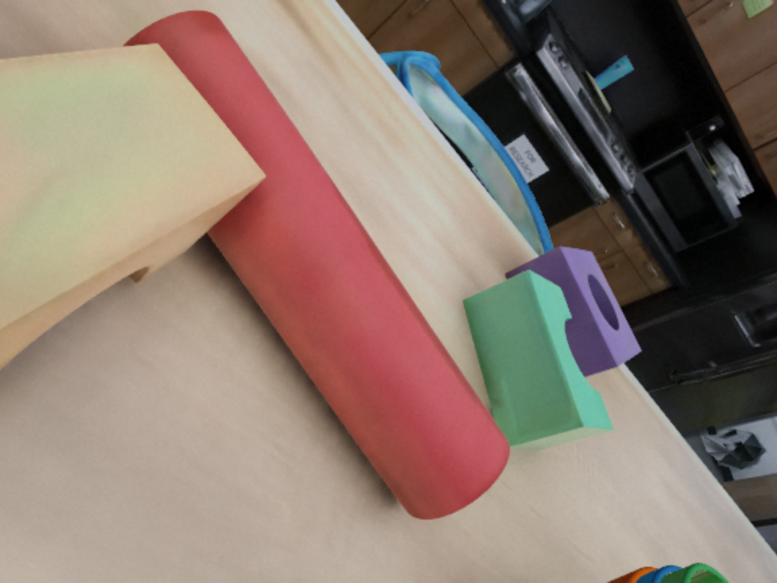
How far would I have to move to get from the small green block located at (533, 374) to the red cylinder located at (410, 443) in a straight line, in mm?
I'd say 104 millimetres.
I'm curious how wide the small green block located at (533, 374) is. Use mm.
It's about 42 millimetres across.
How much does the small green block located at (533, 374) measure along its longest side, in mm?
Approximately 80 millimetres.
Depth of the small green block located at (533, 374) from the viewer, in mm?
216 millimetres from the camera.
